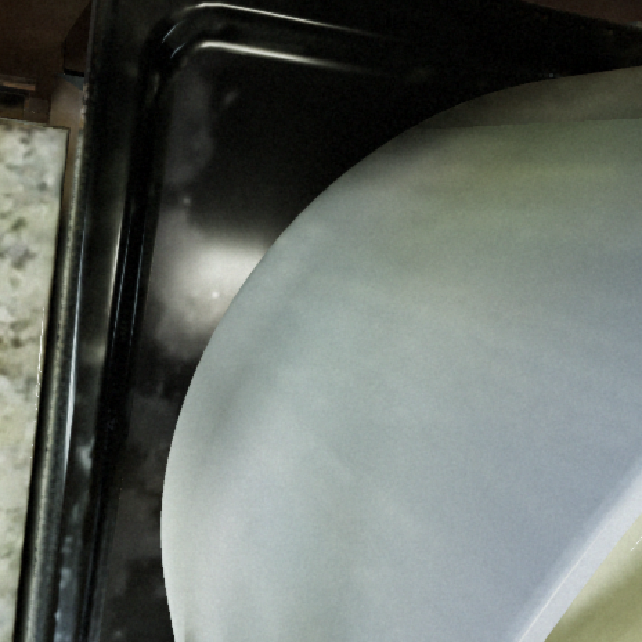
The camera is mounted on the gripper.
* **the spot at [396, 573] vs the spot at [74, 530] farther:** spot at [74, 530]
* **measured distance the spot at [565, 368] to the spot at [505, 212] (cm):** 3.2
* **spatial distance the spot at [396, 573] to the spot at [383, 163] (cm):** 8.9
* **the spot at [383, 163] depth estimate (cm):** 13.6
* **the spot at [565, 368] camera depth (cm):** 7.0
* **measured depth of the spot at [29, 347] (cm):** 24.7
* **larger camera distance the spot at [519, 367] or the spot at [505, 212]:** spot at [505, 212]
